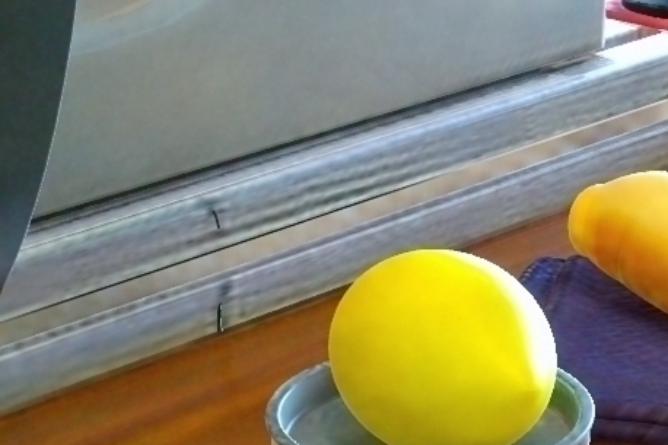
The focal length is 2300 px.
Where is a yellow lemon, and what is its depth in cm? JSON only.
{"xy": [438, 350], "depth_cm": 43.0}
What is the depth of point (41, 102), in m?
0.234
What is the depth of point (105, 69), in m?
0.549
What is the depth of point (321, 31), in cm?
59.5
